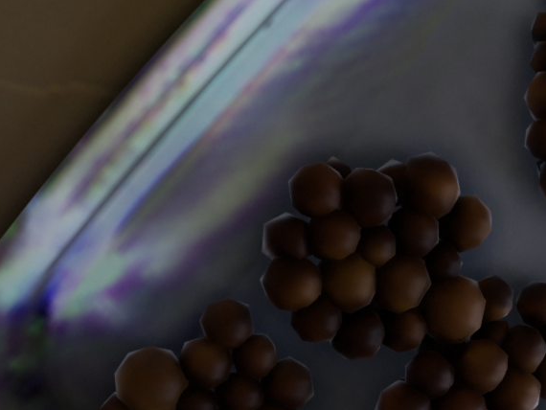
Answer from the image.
Estimate, in the real 3D scene, the distance from point 439,99 to point 249,45. In mm, please. Leave out the unit.
26
Tell me how far into the scene point 198,34 sits, measured from the camera. In mm, please. Leave out the unit.
75
Report the depth value at point 439,99. In mm, please. Leave out the unit.
77
